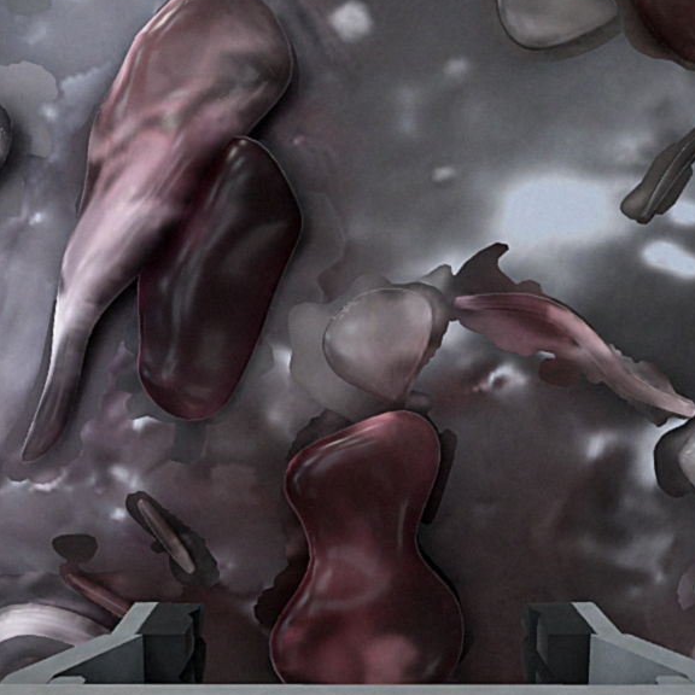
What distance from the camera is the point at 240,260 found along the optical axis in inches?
6.32

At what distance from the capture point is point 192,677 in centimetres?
12.3

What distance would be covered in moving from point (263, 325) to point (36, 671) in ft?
0.313

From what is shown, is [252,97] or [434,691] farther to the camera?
[252,97]

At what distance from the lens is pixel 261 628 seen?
6.88 inches

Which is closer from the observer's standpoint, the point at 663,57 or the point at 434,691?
the point at 434,691

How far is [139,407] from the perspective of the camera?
17.1 centimetres

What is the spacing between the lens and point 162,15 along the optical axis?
151 mm

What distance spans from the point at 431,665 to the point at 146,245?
0.430 ft

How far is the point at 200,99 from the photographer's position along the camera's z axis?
154 millimetres

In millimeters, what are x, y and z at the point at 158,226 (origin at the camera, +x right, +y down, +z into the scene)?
(-46, -29, 155)

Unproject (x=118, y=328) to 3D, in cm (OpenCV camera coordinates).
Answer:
(-6.2, -0.5, 17.0)

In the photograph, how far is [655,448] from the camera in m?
0.174

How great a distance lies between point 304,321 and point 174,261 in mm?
37

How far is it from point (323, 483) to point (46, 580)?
0.086 m

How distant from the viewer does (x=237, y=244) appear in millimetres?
159

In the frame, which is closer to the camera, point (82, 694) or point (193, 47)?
point (82, 694)

